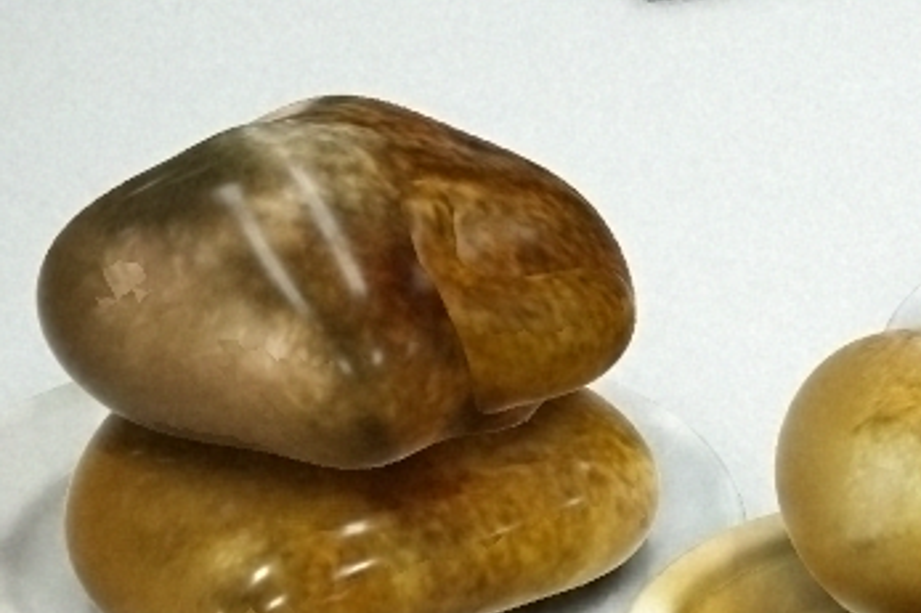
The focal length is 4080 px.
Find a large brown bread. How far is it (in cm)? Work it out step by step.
Pixel: (425, 250)
Endpoints: (61, 366), (594, 207)
Size in pixels = √((594 − 61)² + (366 − 207)²) = 556 px
Real size ≈ 11.8 cm
Distance = focal length × real size / size in pixels = 4080 × 11.8 / 556 = 86.6 cm
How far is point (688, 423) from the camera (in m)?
0.962
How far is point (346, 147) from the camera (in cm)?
86.1
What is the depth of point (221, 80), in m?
1.149
